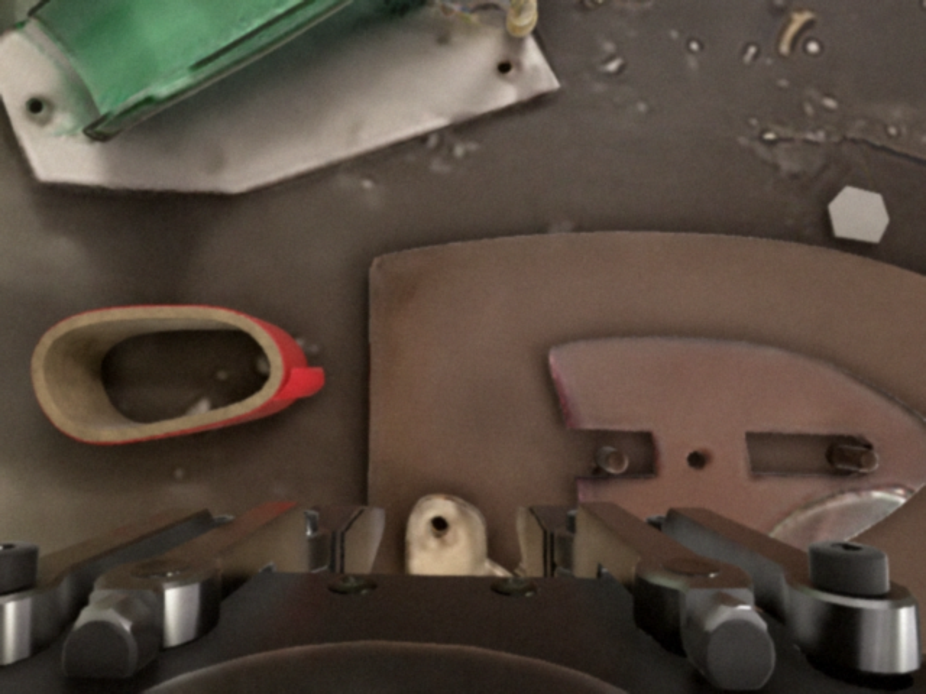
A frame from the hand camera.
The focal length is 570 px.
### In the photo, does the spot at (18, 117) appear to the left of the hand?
yes

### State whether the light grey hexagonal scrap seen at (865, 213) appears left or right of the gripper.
right

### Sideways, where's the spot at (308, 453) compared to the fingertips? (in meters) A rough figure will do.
0.05m left

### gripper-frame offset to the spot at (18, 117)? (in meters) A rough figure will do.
0.14m left / 0.12m up / 0.01m forward

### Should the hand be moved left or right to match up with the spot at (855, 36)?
right

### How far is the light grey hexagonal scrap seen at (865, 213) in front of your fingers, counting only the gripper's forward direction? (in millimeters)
14mm

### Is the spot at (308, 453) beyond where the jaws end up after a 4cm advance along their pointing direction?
no

